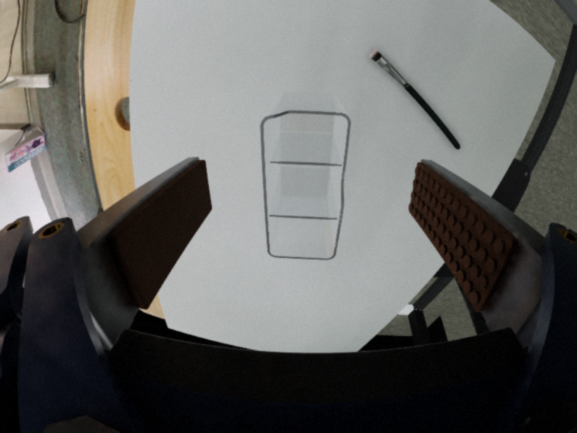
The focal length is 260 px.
the move, not forward, that aims the claw at the makeup brush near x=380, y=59?
right 7.0 cm, then up 7.1 cm

Guess how far the makeup brush is from the lens.
20.0 cm

